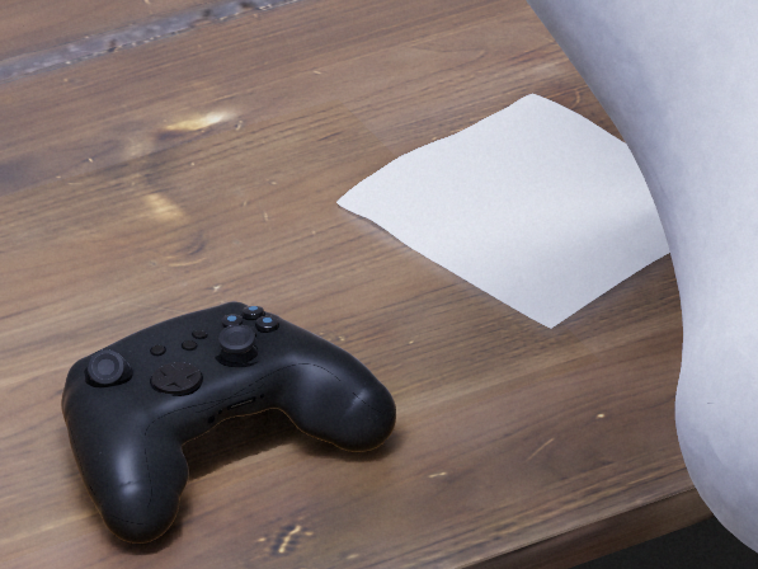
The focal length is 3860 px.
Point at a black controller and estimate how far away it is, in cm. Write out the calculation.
Position in the image: (131, 437)
Opposite edges: (76, 464), (347, 351)
Apparent span = √((347 − 76)² + (464 − 351)²) = 294 px
Physical span ≈ 14.2 cm
Distance from the camera = focal length × physical span ÷ apparent span = 3860 × 14.2 ÷ 294 = 186.4 cm
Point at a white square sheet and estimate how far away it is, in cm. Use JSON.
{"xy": [455, 202], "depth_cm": 197.9}
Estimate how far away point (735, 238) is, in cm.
129.2
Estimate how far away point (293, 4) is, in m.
2.128
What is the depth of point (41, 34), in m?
2.092
